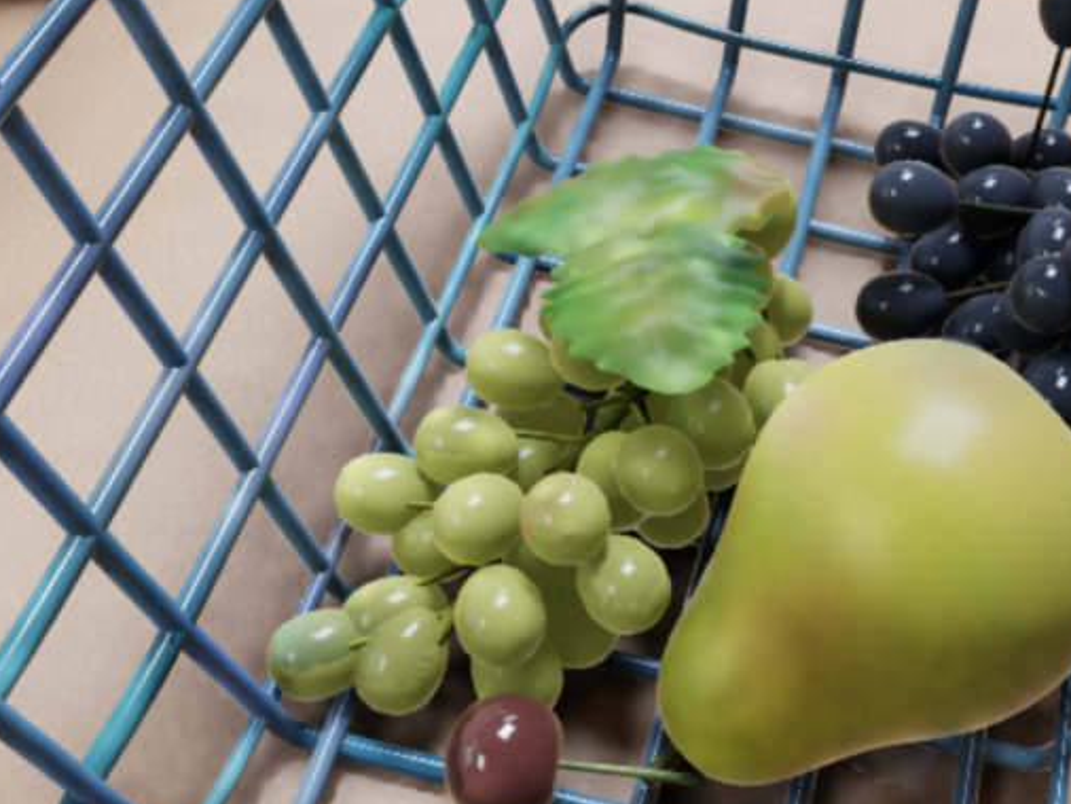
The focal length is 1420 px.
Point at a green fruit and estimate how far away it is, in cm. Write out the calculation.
Position in the image: (985, 546)
Opposite edges: (830, 763), (1005, 365)
Span in pixels = √((1005 - 830)² + (763 - 365)²) = 435 px
Physical span ≈ 7.4 cm
Distance from the camera = focal length · physical span / span in pixels = 1420 · 7.4 / 435 = 24.2 cm
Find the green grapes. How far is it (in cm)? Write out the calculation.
Position in the image: (646, 267)
Opposite edges: (413, 710), (732, 150)
Span in pixels = √((732 - 413)² + (710 - 150)²) = 644 px
Physical span ≈ 12.1 cm
Distance from the camera = focal length · physical span / span in pixels = 1420 · 12.1 / 644 = 26.7 cm
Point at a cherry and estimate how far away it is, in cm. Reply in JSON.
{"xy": [511, 760], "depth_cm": 23.7}
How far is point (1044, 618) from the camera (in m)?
0.226
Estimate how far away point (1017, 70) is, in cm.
38.8
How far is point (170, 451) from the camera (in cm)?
29.7
